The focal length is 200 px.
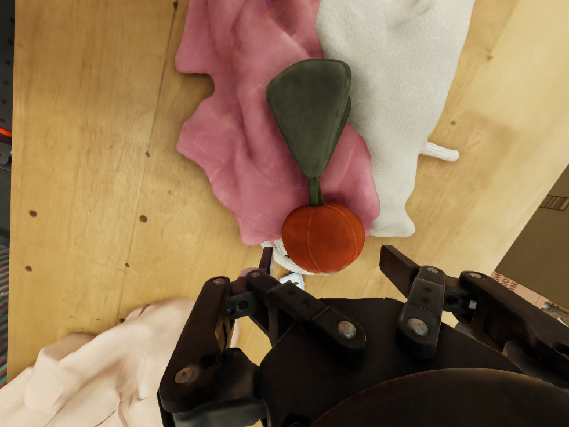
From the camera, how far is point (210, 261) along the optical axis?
0.844ft

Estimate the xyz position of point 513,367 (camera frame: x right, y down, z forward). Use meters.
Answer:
(0.071, 0.048, 0.059)

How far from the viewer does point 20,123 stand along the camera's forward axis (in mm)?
222

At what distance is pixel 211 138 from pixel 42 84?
7.30 inches

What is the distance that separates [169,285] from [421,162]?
0.35 meters

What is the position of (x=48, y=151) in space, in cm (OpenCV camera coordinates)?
(-26.3, -6.9, 22.9)

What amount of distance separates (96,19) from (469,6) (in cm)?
32.3

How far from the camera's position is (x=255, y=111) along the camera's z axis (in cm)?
17.3

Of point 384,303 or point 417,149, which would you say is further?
point 417,149

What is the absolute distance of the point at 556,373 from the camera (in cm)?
6.1

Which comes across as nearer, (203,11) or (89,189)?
(203,11)

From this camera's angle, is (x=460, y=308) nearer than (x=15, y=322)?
Yes

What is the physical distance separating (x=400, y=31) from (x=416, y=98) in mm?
48

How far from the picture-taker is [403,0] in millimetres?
162

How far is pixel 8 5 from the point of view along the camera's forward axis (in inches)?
10.18

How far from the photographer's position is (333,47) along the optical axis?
0.478 ft

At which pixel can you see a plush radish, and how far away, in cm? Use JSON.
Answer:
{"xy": [316, 228], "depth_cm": 17.1}

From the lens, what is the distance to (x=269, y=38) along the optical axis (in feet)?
0.49
